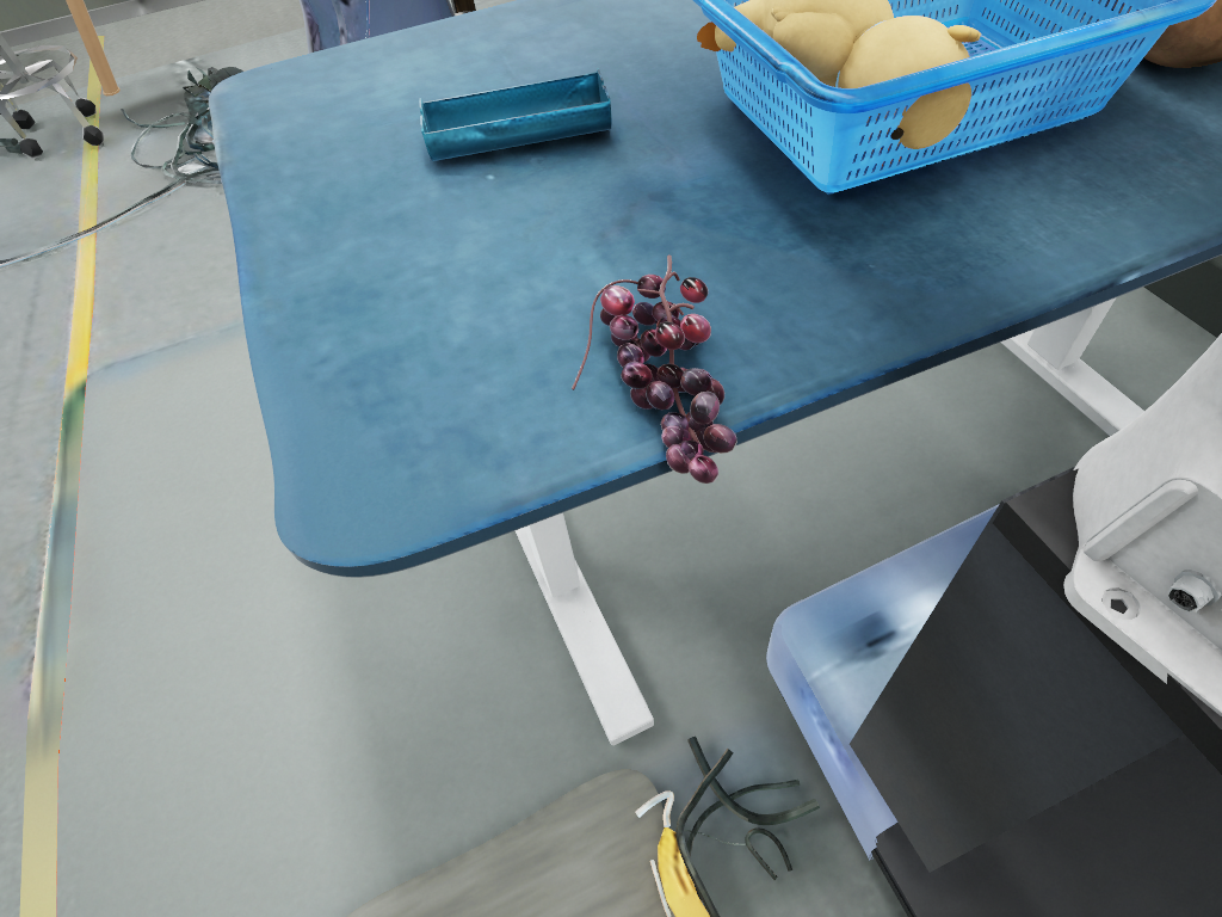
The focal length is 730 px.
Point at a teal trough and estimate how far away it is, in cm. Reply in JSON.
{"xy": [442, 135], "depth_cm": 65.4}
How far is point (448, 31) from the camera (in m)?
0.859
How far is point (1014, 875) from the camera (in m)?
0.875
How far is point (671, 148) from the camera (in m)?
0.674
